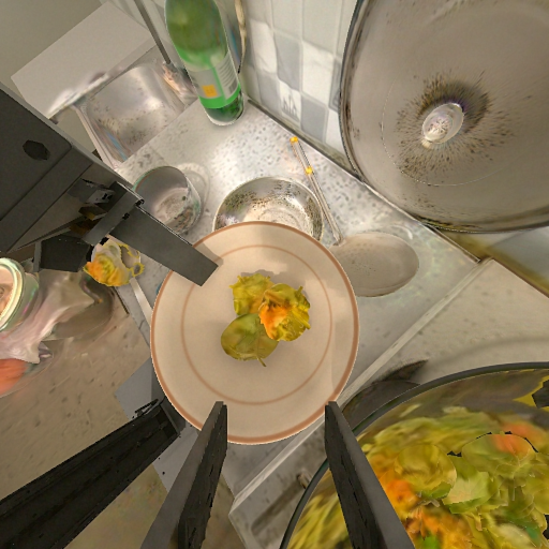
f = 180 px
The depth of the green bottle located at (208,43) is 35.7 centimeters.
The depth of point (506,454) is 13.3 centimeters.
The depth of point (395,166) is 30.6 centimeters.
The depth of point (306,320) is 17.0 centimeters.
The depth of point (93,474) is 48.0 centimeters.
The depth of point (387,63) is 22.7 centimeters.
